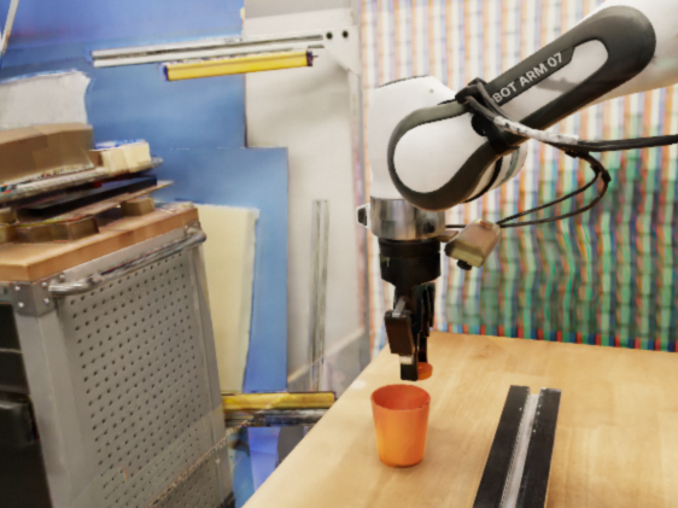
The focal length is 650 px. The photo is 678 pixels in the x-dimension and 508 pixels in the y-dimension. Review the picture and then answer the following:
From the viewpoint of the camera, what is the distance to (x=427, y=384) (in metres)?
1.044

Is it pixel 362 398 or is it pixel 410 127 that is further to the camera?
pixel 362 398

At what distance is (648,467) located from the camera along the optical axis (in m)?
0.787

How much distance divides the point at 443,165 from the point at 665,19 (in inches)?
8.37

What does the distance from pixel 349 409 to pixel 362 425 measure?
0.171 ft

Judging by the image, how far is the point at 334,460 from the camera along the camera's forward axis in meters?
0.853

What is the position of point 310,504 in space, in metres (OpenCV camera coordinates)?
(-0.033, 0.294, 0.766)

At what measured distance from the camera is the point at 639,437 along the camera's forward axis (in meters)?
0.852

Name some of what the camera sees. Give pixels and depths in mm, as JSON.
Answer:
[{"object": "orange cup", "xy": [402, 431], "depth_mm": 802}, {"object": "long black slab", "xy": [527, 443], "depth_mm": 768}]

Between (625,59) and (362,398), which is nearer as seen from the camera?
(625,59)

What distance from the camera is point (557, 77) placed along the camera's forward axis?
0.536m

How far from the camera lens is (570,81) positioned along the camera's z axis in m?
0.532

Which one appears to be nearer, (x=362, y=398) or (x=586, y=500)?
(x=586, y=500)

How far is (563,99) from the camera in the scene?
53.6 centimetres

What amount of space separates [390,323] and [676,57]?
39.1cm

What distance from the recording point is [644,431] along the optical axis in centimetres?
86.5

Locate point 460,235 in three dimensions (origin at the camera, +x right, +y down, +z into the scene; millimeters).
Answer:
(134, -20, 713)

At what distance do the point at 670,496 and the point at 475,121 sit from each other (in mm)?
494
